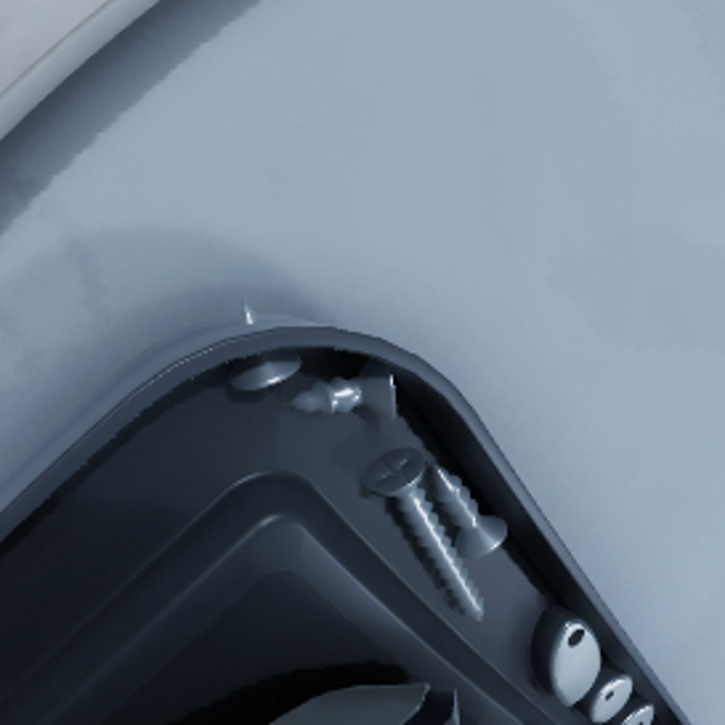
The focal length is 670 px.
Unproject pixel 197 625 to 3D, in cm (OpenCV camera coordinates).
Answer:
(-1.6, 2.4, 5.7)

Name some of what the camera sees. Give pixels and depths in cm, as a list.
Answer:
- loose screw (383, 399): 5.8 cm
- silver cam fitting (577, 670): 8.1 cm

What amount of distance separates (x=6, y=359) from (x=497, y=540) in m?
0.05

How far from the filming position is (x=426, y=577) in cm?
7.2

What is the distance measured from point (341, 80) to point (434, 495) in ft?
0.14

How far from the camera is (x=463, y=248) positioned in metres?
0.07

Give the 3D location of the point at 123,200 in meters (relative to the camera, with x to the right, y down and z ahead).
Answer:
(-0.021, -0.013, 0.054)

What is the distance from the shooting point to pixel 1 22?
3.4 centimetres

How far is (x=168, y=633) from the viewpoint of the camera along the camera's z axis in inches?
2.18

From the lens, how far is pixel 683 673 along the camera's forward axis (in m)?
0.11

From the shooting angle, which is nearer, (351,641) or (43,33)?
(43,33)

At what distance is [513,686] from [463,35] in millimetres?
82

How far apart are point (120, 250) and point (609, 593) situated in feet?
0.27

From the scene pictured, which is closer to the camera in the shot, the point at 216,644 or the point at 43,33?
the point at 43,33

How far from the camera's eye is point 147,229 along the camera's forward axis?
55mm

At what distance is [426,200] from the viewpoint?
2.61 inches

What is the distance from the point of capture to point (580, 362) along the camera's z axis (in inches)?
3.17
